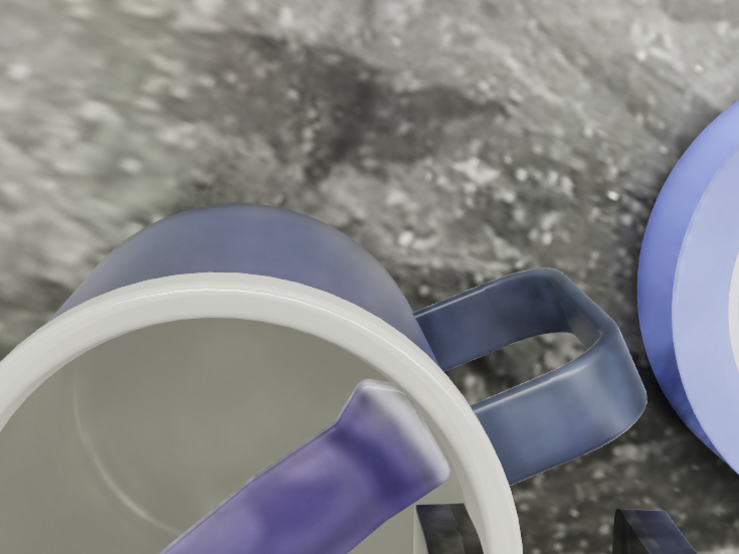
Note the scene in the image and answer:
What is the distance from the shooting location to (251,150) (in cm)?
25.9

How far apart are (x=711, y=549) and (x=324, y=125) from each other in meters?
0.140

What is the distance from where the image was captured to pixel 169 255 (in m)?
0.194

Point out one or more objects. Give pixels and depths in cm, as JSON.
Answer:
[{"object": "blue tape roll", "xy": [702, 296], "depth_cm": 24.7}]

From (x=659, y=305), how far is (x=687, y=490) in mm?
54

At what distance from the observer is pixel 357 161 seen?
26.2cm

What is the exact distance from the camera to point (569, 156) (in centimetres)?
26.5

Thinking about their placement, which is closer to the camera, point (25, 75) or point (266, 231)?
point (266, 231)

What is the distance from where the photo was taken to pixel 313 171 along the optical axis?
0.857 feet

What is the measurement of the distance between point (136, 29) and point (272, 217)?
5.6cm

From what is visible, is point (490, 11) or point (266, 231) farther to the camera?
point (490, 11)

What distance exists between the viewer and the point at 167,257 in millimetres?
193

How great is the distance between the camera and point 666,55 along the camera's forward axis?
0.262m

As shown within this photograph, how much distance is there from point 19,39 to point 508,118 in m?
0.113

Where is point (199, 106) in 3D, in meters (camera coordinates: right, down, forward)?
(-0.039, -0.039, 0.256)

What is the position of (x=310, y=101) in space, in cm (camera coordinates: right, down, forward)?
(-1.4, -4.0, 25.8)

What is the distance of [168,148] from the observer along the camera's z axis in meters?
0.258
